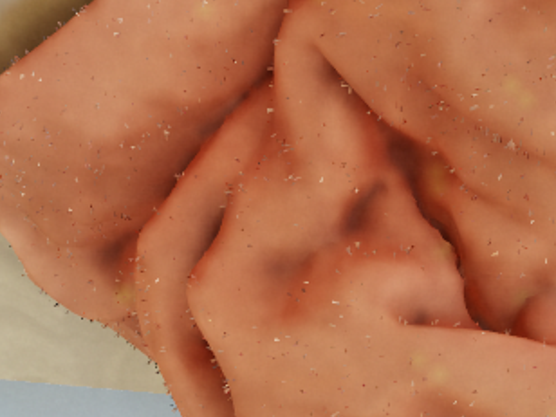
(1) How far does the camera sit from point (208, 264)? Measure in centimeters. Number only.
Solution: 32
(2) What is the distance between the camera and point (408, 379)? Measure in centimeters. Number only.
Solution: 30
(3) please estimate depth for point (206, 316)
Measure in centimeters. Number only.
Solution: 32
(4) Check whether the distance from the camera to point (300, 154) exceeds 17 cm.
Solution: Yes.
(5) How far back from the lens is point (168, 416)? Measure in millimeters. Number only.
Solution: 548
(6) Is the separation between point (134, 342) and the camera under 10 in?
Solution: No.
